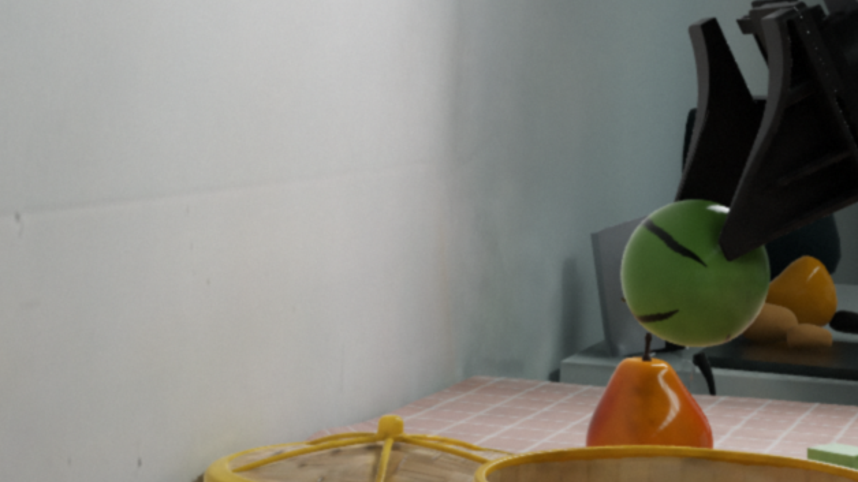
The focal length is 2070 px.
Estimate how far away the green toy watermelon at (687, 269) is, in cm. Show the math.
Actual span ≈ 7.4 cm
Opposite edges: (643, 221), (744, 330)
Span in pixels = √((744 - 643)² + (330 - 221)²) = 149 px
Distance = focal length · actual span / span in pixels = 2070 · 7.4 / 149 = 102.8 cm
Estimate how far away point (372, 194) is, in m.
1.550
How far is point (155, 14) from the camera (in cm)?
116.1
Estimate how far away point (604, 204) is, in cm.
236.4
